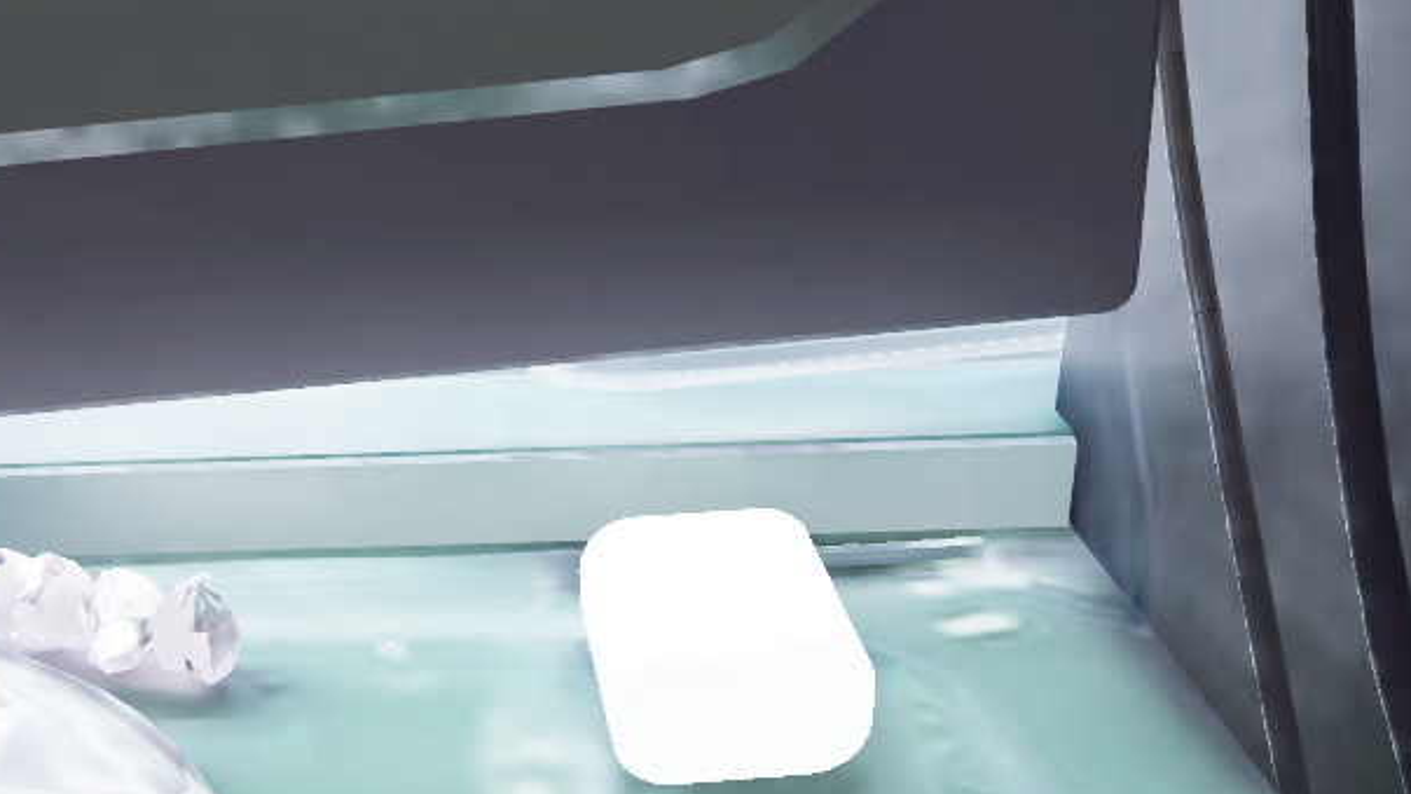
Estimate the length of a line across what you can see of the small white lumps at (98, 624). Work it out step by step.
True span ≈ 1.6 cm
Endpoints: (93, 665), (105, 569)
Span in pixels = √((105 - 93)² + (665 - 569)²) = 97 px
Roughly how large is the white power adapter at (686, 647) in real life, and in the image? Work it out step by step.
True span ≈ 4.1 cm
Endpoints: (592, 655), (856, 635)
Span in pixels = √((856 - 592)² + (655 - 635)²) = 265 px
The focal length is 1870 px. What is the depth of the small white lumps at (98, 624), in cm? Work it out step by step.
Distance = focal length · true span / span in pixels = 1870 · 1.6 / 97 = 30.8 cm
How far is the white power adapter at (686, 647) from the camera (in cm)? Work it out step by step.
Distance = focal length · true span / span in pixels = 1870 · 4.1 / 265 = 28.9 cm
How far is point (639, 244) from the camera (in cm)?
23.3
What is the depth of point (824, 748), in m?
0.29
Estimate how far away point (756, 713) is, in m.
0.28
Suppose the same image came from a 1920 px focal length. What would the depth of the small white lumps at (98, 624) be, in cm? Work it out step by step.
Distance = focal length · true span / span in pixels = 1920 · 1.6 / 97 = 31.7 cm
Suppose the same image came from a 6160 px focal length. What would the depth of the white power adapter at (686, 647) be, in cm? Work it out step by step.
Distance = focal length · true span / span in pixels = 6160 · 4.1 / 265 = 95.3 cm
